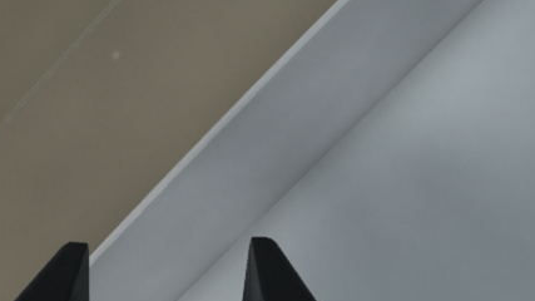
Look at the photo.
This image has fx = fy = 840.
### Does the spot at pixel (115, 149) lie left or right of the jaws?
left

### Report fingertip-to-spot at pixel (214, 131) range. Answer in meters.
0.053

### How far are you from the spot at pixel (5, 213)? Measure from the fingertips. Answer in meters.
0.141

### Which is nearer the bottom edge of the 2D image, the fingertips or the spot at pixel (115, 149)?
the fingertips

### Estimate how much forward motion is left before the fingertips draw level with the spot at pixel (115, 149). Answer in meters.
0.105

